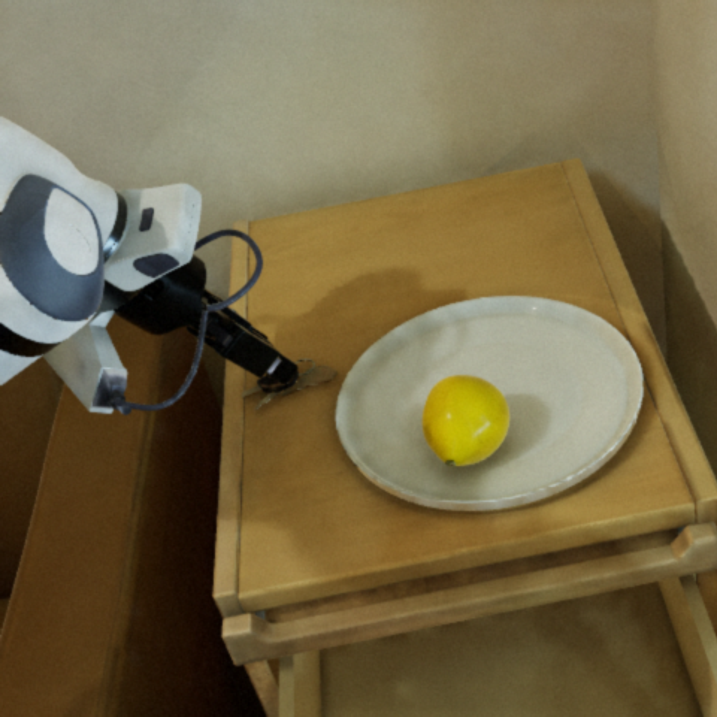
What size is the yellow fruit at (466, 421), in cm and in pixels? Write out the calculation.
Real size ≈ 7.1 cm
Edges: (466, 375), (466, 464)
Size in the image = 464 - 375 = 89 px
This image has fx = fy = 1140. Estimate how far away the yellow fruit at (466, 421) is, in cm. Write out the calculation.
Distance = focal length · real size / size in the image = 1140 · 7.1 / 89 = 90.9 cm
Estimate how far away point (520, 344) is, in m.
1.052
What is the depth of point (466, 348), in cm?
105.8
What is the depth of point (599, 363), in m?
1.013
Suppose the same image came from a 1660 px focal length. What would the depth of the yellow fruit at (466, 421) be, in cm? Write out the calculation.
Distance = focal length · real size / size in the image = 1660 · 7.1 / 89 = 132.4 cm
